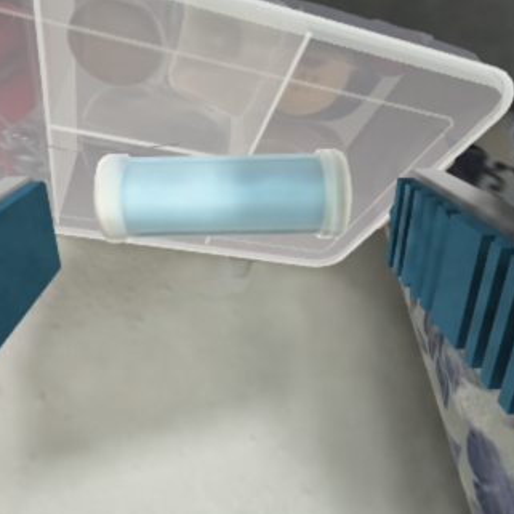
The camera is separated from the pale blue thread spool by 9 cm.
The pale blue thread spool is roughly 2 cm across.
End to end, the pale blue thread spool spans about 6 cm.
